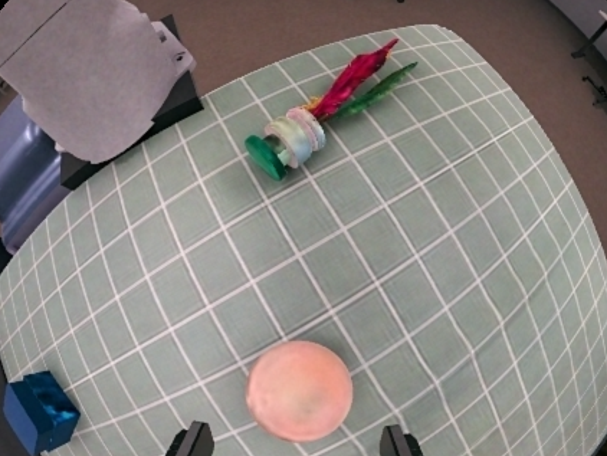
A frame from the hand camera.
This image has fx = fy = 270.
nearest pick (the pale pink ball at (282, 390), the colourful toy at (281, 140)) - the pale pink ball
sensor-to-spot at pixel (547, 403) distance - 14.8 cm
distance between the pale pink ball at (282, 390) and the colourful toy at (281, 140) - 15.5 cm
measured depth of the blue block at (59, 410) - 13.4 cm
